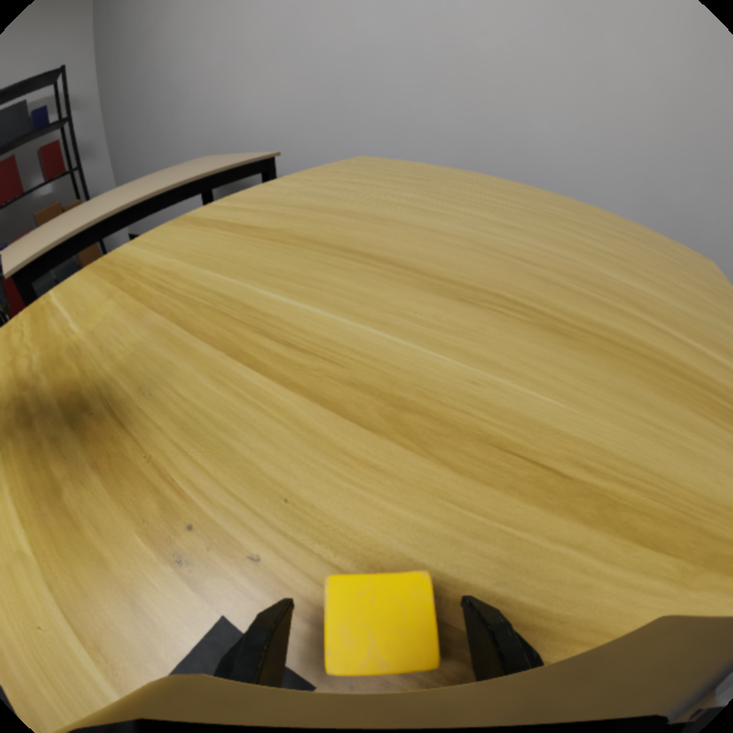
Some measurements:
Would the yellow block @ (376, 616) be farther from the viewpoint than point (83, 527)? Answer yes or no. no
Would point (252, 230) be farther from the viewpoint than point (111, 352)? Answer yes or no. yes
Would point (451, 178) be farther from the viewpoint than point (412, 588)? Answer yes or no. yes
